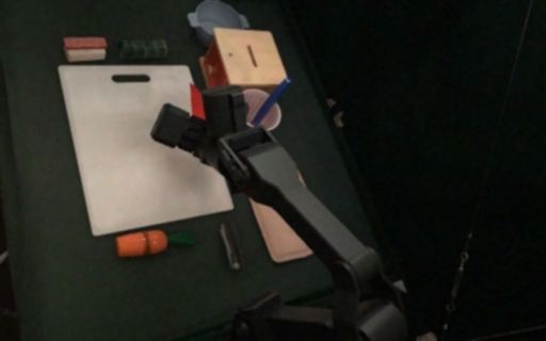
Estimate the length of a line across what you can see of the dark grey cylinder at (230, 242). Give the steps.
Actual size ≈ 9.5 cm
Opposite edges: (225, 222), (237, 269)
Size in pixels = √((237 − 225)² + (269 − 222)²) = 49 px
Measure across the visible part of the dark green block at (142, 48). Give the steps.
Actual size ≈ 10.7 cm
Opposite edges: (117, 49), (167, 48)
Size in pixels = √((167 − 117)² + (49 − 48)²) = 50 px
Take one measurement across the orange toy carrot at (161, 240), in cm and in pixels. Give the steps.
Actual size ≈ 13.8 cm
Opposite edges: (116, 247), (191, 236)
Size in pixels = √((191 − 116)² + (247 − 236)²) = 76 px
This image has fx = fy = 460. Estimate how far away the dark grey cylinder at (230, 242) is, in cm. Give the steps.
Distance = focal length × actual size ÷ size in pixels = 460 × 9.5 ÷ 49 = 89.2 cm
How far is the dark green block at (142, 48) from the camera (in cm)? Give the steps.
Distance = focal length × actual size ÷ size in pixels = 460 × 10.7 ÷ 50 = 98.4 cm
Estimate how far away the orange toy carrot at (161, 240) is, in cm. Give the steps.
Distance = focal length × actual size ÷ size in pixels = 460 × 13.8 ÷ 76 = 83.5 cm
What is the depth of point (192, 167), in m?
0.961
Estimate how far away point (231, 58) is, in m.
0.998
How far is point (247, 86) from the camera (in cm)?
101.4
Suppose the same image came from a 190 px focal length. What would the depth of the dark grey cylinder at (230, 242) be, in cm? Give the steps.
Distance = focal length × actual size ÷ size in pixels = 190 × 9.5 ÷ 49 = 36.8 cm
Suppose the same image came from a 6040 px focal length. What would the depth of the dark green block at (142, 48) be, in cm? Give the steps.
Distance = focal length × actual size ÷ size in pixels = 6040 × 10.7 ÷ 50 = 1292.6 cm
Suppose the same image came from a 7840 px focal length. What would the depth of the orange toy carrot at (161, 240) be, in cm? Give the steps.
Distance = focal length × actual size ÷ size in pixels = 7840 × 13.8 ÷ 76 = 1423.6 cm
